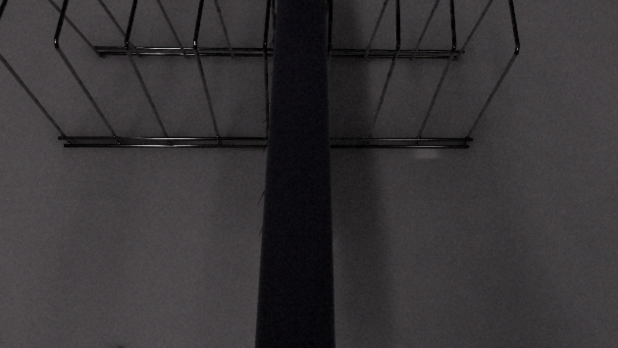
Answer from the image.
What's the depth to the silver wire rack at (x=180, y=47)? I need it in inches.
14.1 inches
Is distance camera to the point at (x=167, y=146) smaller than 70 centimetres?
yep
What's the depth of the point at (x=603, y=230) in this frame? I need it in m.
0.332 metres
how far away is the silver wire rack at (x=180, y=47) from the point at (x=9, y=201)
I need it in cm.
16.6 centimetres
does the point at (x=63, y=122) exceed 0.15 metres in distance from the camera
yep
